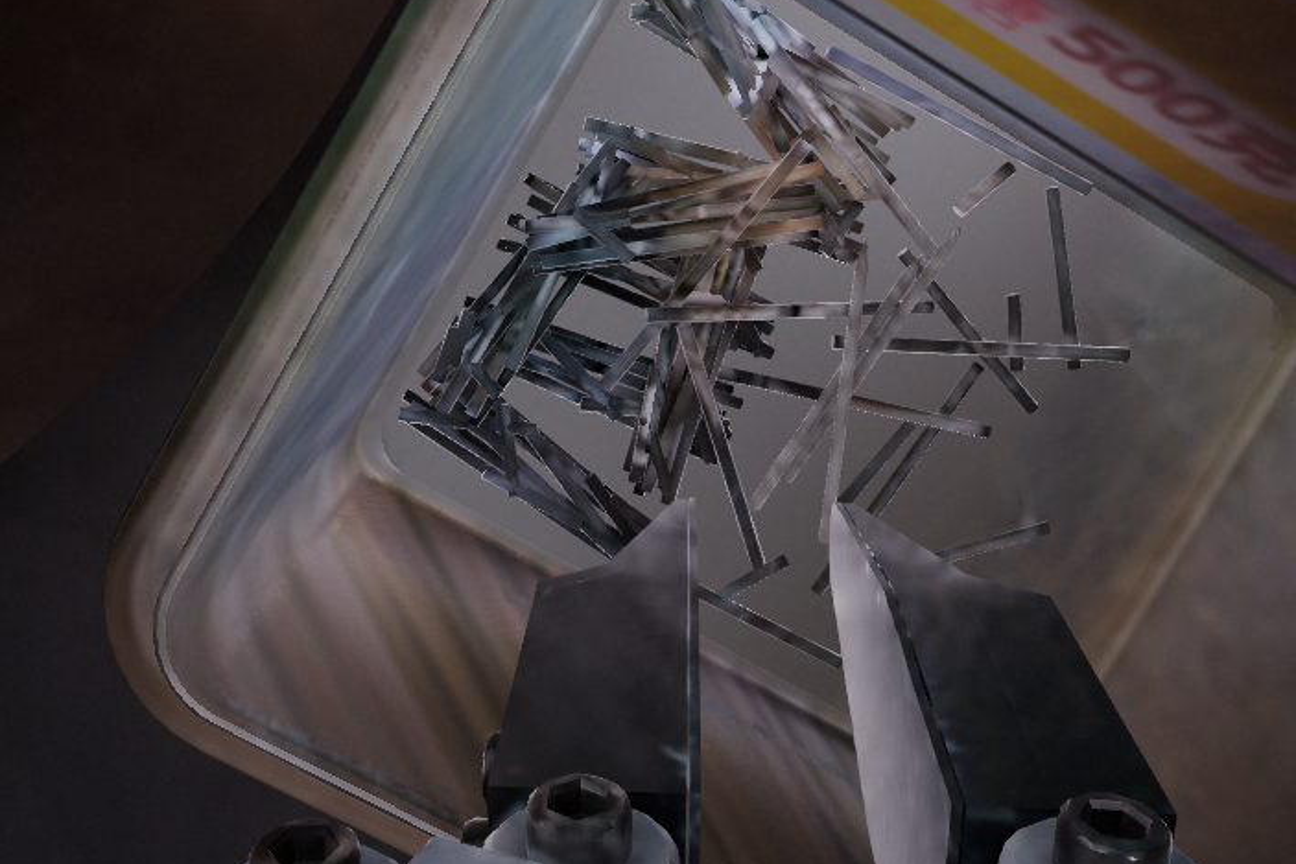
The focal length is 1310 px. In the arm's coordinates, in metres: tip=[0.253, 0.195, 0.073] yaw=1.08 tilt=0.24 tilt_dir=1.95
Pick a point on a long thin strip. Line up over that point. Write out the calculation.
Long thin strip: pixel (985, 135)
Where the gripper would land: (623, 373)
Error right in the image ≈ 0.074 m
Error up in the image ≈ 0.049 m
Image right, in the arm's axes = (cos(yaw), sin(yaw)) = (cos(1.08), sin(1.08)) = (0.471, 0.882)
Image up, in the arm's axes = (-sin(yaw), cos(yaw)) = (-0.882, 0.471)
Move = error right × image right + error up × image up = 0.074 × (0.471, 0.882) + 0.049 × (-0.882, 0.471) = (-0.008, 0.088) m
New position = tip + move = (0.253, 0.195) + (-0.008, 0.088) = (0.245, 0.283) m
Length of the move = √((-0.008)² + 0.088²) = 0.088 m
Lined up before moving (within 0.02 m)? 0.088 ≥ 0.02, so no
